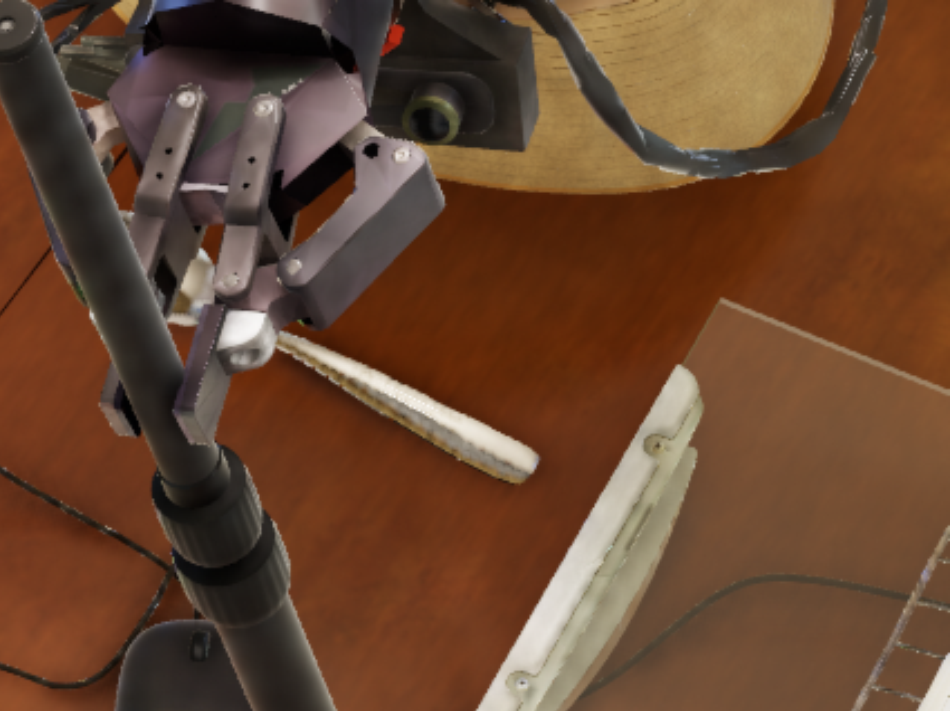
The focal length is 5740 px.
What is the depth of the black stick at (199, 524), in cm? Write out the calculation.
Actual span ≈ 3.0 cm
Opposite edges: (167, 538), (259, 499)
Apparent span = sqrt((259 - 167)^2 + (538 - 499)^2) = 100 px
Distance from the camera = focal length * actual span / apparent span = 5740 * 3.0 / 100 = 172.2 cm
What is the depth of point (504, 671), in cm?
212.0
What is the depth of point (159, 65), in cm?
175.0
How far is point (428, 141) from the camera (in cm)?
181.9
